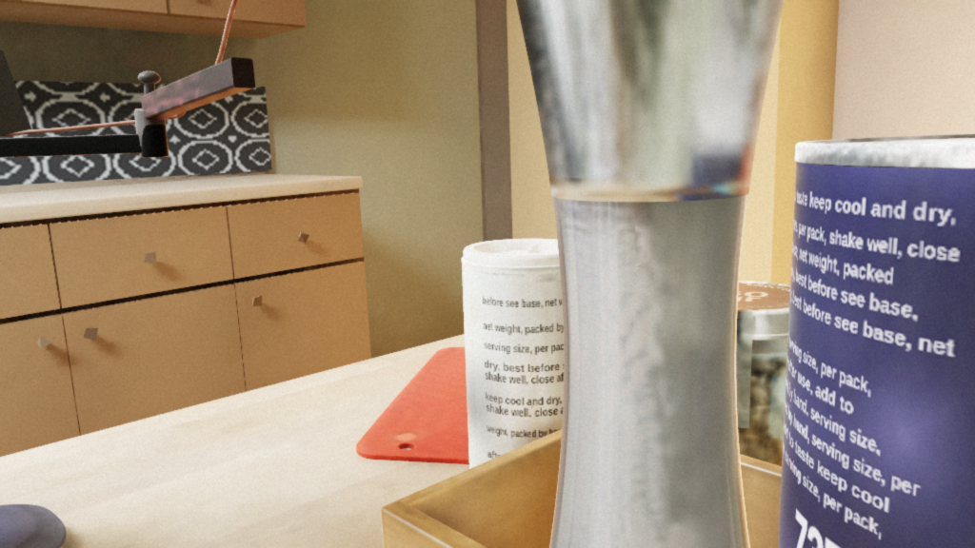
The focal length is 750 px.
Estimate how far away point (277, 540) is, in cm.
28.8
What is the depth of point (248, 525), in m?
0.300
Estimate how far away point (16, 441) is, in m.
1.727
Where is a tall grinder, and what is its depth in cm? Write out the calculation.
Location: (666, 369)
Endpoints: (563, 371), (736, 371)
Span in the image = 736 - 563 = 173 px
Physical span ~ 4.0 cm
Depth = focal length * physical span / span in the image = 750 * 4.0 / 173 = 17.3 cm
